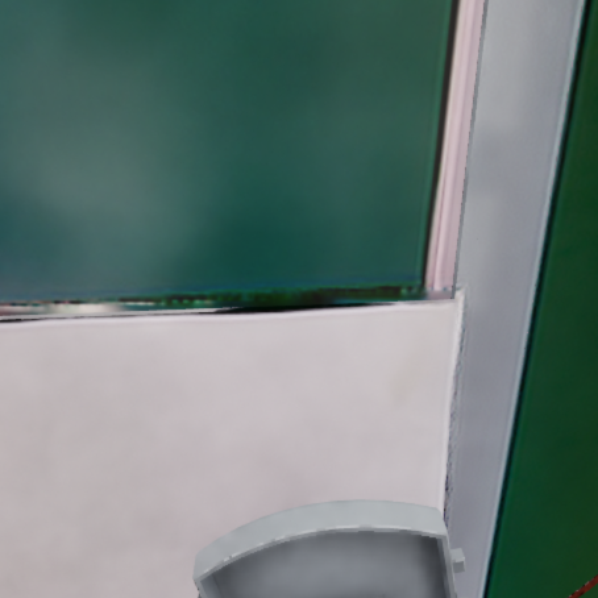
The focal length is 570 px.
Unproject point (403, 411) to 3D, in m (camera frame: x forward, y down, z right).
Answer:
(0.210, 0.041, 0.038)

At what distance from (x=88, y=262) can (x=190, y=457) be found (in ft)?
0.257

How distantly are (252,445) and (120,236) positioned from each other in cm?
8.8

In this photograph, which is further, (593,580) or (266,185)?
(266,185)

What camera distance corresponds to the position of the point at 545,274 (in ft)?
0.696

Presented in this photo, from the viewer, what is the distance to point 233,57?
18.3cm

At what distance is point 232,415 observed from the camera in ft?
0.672

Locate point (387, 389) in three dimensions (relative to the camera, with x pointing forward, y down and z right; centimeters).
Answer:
(20.8, 3.3, 3.2)

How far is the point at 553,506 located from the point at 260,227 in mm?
167

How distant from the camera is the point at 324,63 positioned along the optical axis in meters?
0.187

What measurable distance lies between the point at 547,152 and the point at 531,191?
0.014 metres

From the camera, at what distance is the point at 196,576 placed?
13.1cm

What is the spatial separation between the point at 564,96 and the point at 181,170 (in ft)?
0.427

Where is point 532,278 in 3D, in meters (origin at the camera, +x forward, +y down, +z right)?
(0.212, -0.007, 0.085)

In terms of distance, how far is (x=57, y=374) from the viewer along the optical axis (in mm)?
193

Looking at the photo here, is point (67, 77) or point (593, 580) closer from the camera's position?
point (593, 580)

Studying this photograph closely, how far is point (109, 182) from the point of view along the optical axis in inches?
7.36

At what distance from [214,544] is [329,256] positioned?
0.104 meters

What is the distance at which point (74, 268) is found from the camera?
0.631ft

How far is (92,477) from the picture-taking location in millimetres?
205
